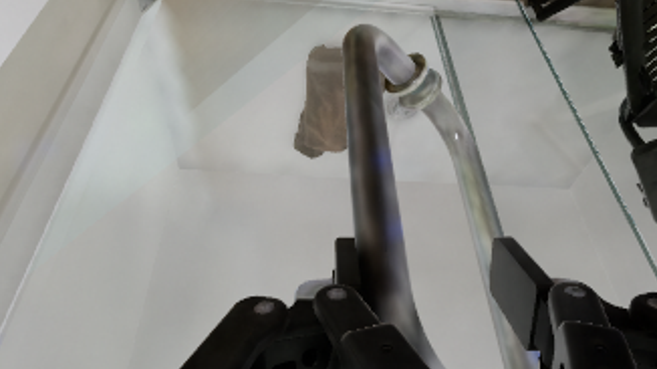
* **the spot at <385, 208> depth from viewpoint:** 17.0 centimetres
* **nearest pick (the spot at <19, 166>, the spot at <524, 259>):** the spot at <524, 259>
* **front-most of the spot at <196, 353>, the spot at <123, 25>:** the spot at <196, 353>
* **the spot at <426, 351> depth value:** 14.3 centimetres
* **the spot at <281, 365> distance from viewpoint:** 11.4 centimetres
